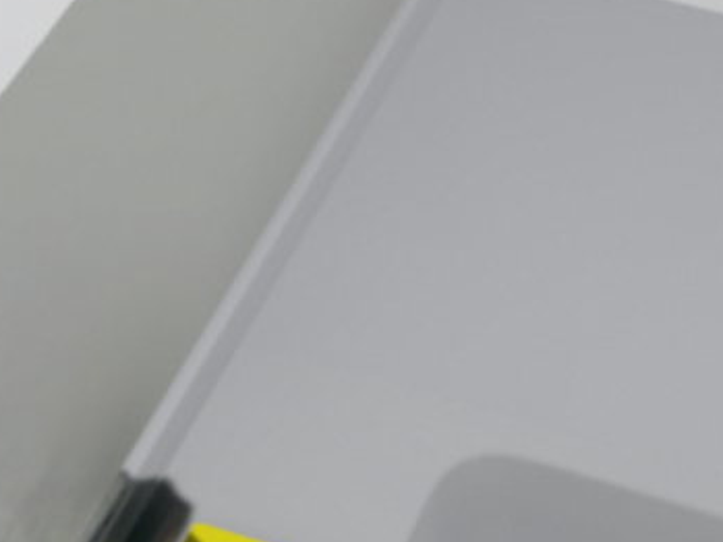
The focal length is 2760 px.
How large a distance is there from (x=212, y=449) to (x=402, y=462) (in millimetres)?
127

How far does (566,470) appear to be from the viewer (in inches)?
72.00

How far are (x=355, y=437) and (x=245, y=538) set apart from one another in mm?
132

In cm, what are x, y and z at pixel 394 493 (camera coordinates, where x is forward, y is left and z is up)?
(180.8, -2.2, -14.6)

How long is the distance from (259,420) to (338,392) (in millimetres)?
60

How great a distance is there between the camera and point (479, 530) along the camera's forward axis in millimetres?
1879

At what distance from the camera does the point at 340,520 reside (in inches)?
70.45

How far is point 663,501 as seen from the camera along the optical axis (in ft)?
5.943

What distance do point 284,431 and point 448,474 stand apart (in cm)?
11.4

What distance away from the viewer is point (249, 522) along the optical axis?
1.787 m

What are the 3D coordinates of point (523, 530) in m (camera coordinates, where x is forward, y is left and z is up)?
(1.875, -0.110, -0.177)

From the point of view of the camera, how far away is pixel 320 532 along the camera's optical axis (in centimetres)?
178.1

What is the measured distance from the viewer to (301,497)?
1.804m

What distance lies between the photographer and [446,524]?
6.080 ft

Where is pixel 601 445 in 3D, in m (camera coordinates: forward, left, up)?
(1.842, -0.161, -0.117)

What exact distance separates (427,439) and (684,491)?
6.88 inches

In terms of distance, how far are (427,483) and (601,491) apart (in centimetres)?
11.7

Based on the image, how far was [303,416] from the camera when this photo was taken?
6.094ft
